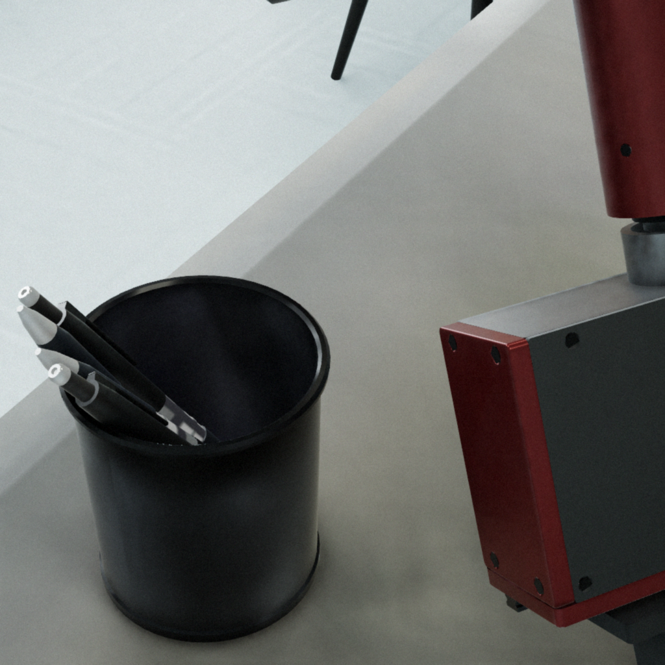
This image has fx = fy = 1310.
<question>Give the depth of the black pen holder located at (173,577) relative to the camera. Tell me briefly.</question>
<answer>44.0 cm, roughly.</answer>
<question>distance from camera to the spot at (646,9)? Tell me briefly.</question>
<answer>About 35.5 cm from the camera.</answer>
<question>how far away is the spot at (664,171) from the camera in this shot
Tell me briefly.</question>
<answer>Somewhere near 36.5 cm.</answer>
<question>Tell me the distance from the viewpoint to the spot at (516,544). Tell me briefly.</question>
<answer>Around 37.5 cm.</answer>
